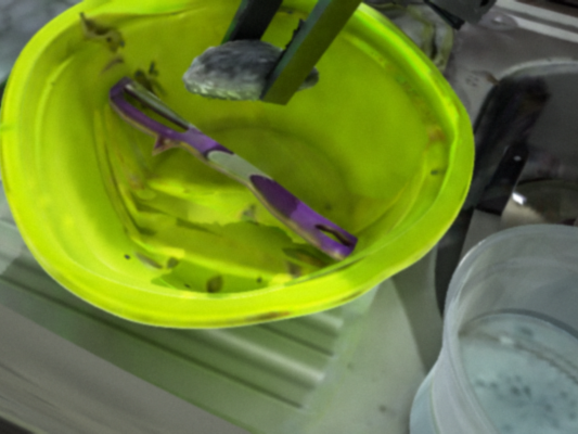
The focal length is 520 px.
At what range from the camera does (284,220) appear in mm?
310

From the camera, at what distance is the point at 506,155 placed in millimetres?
510

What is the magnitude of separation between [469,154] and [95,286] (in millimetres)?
176

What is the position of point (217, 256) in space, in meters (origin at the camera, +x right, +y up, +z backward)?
(-0.044, -0.024, -0.319)

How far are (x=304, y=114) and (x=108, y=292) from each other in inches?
8.53

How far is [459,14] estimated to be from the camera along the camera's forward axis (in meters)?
0.220

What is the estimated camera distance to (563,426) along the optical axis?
0.723 ft

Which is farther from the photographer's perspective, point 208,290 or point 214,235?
point 214,235

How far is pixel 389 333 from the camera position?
0.298 m

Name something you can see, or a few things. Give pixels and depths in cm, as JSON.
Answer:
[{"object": "purple peeler", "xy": [297, 217], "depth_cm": 31.2}, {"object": "black handled knife", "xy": [476, 231], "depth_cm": 47.2}]

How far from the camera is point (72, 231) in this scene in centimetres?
23.5

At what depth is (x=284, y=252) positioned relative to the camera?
322 mm

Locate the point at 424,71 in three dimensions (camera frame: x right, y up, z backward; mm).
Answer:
(76, 82, -290)

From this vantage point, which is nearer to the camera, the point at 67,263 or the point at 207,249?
the point at 67,263

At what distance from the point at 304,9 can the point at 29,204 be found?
212 millimetres

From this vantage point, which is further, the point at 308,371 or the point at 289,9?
the point at 289,9

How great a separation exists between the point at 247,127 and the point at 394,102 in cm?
11.8

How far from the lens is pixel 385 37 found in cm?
31.3
